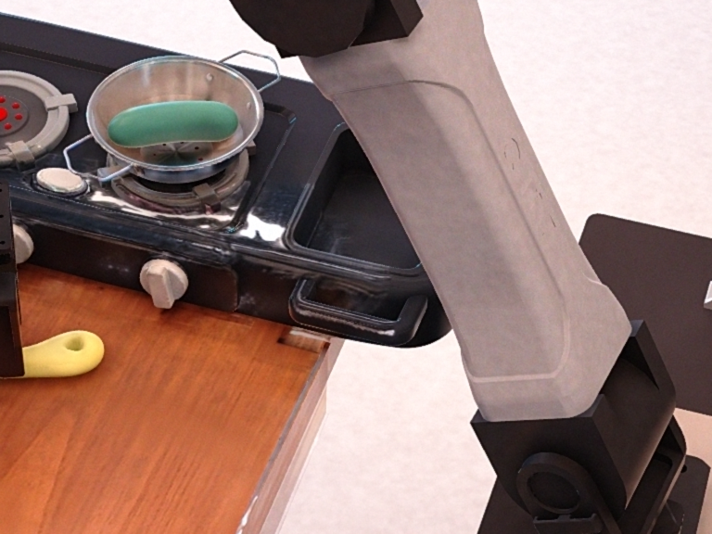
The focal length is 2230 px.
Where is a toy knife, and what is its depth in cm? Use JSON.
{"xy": [79, 355], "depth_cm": 118.7}
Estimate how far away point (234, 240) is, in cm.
120.9
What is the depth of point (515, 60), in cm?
256.7
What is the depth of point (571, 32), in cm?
260.8
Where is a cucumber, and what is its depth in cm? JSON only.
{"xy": [138, 124], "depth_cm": 123.3}
